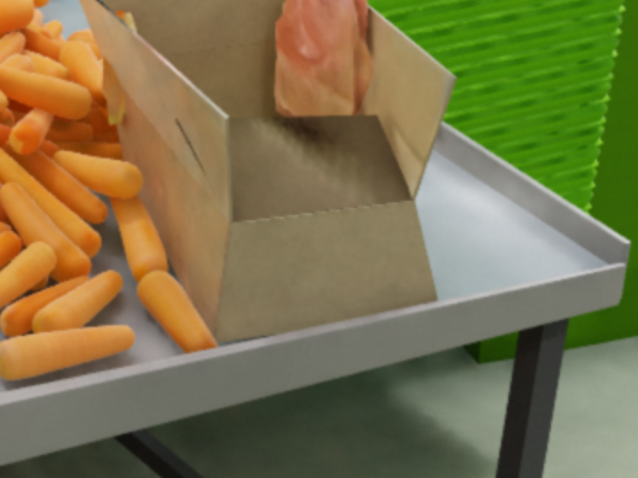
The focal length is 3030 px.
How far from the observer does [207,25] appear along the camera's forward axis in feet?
11.837

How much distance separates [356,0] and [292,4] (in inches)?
3.94

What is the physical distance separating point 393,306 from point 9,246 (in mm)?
436

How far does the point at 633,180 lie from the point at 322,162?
1.776m

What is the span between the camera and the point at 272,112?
370.0cm

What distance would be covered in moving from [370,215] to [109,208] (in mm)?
385

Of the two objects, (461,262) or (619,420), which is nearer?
(461,262)

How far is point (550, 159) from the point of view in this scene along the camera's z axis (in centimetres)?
454.0

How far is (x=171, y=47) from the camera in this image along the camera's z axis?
359.3 cm

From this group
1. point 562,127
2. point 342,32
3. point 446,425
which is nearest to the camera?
point 342,32

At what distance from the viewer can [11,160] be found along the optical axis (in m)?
3.471

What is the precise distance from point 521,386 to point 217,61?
21.12 inches

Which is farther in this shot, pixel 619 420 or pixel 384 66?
pixel 619 420

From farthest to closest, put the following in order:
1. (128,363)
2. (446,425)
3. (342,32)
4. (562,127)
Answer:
(446,425), (562,127), (342,32), (128,363)

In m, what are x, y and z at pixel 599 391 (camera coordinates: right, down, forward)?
(0.464, 0.253, 5.028)

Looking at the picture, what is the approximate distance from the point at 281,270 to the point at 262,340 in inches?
3.46

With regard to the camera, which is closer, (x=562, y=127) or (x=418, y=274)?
(x=418, y=274)

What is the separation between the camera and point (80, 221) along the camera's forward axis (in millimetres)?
3435

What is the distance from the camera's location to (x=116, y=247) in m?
3.493

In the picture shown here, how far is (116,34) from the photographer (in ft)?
11.236

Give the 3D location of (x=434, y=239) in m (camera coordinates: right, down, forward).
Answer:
(0.137, 0.000, 3.610)

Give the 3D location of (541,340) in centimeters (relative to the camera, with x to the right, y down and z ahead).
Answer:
(26.5, 12.1, 361.9)

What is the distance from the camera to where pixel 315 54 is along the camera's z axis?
3.501 metres
